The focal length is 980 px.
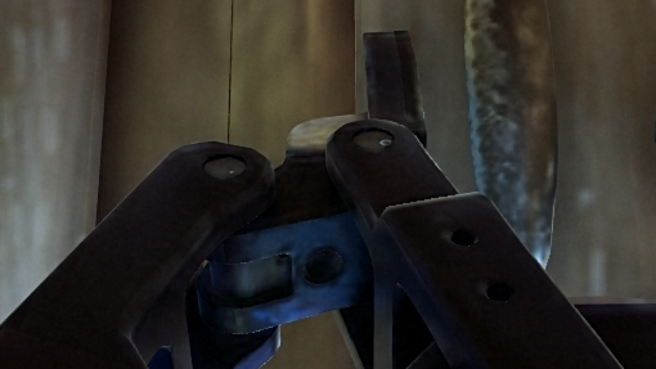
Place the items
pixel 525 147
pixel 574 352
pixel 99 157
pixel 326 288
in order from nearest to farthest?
1. pixel 574 352
2. pixel 326 288
3. pixel 525 147
4. pixel 99 157

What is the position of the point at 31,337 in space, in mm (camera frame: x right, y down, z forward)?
(-27, 14, 91)

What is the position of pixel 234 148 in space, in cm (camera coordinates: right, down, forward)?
(-1.1, -0.4, 12.1)

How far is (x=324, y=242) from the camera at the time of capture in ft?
0.398

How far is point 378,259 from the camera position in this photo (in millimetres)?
104

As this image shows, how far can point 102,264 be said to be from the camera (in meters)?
0.100

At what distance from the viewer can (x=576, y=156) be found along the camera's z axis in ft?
0.567

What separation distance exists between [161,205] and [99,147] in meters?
0.091

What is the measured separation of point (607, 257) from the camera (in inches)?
6.64

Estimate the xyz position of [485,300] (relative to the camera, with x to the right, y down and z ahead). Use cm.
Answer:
(1.4, 1.0, 8.7)

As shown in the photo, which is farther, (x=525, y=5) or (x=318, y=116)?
(x=318, y=116)

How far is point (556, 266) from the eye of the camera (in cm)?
16.7

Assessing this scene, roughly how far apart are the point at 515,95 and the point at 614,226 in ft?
0.114

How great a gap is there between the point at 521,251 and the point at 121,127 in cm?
12.6

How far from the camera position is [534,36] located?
0.157 m

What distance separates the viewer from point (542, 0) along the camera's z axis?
0.160m

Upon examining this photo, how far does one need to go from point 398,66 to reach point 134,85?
2.95 inches

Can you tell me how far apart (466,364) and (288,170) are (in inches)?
2.03

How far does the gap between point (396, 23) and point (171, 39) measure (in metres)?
0.052

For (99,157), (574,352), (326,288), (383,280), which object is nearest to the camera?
(574,352)

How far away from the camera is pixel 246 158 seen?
119mm

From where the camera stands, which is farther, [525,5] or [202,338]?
[525,5]

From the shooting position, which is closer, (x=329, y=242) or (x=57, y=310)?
(x=57, y=310)
